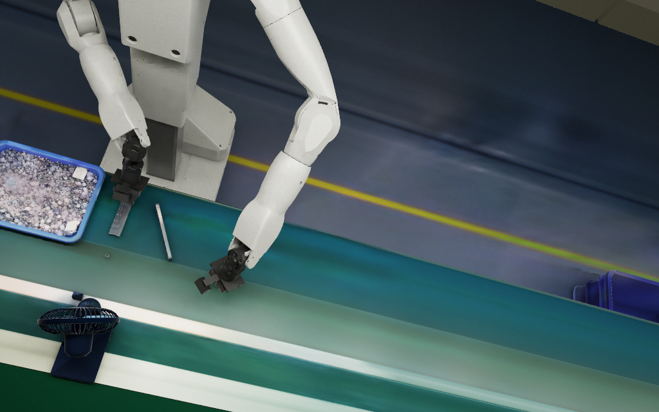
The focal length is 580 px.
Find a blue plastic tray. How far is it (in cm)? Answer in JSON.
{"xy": [49, 155], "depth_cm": 181.3}
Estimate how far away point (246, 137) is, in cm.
296.4
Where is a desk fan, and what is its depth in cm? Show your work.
Pixel: (76, 346)
Endpoints: (55, 375), (88, 298)
Size in pixels = √((88 − 55)² + (375 − 298)²) = 84 px
Real size ≈ 22.4 cm
Depth = focal length × real size / size in pixels = 580 × 22.4 / 84 = 154.7 cm
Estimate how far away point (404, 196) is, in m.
3.082
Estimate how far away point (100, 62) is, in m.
1.681
